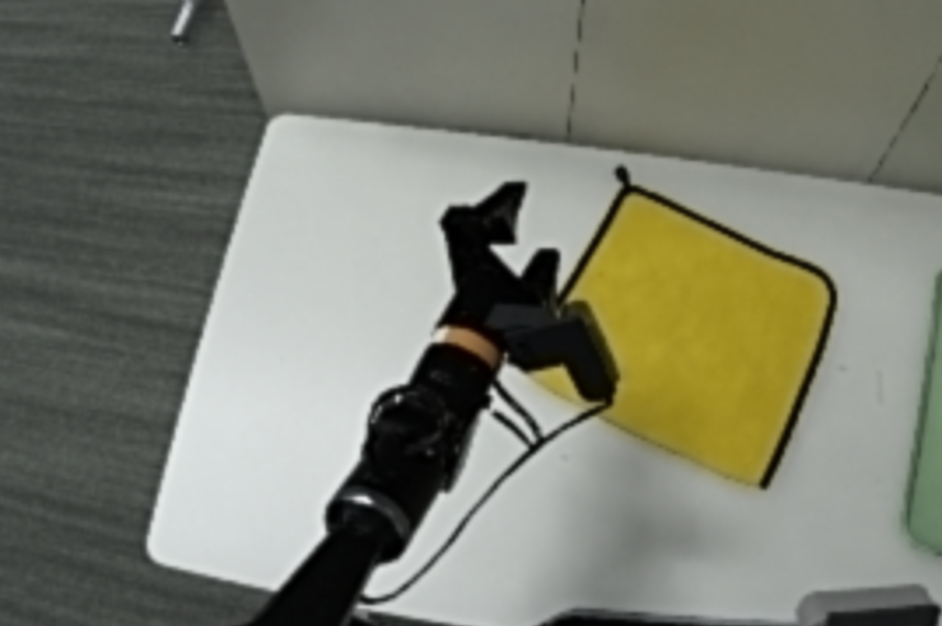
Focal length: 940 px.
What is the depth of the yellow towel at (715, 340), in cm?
108.6
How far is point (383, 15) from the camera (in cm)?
103.2
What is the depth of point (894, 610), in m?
0.435
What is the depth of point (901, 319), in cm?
104.9
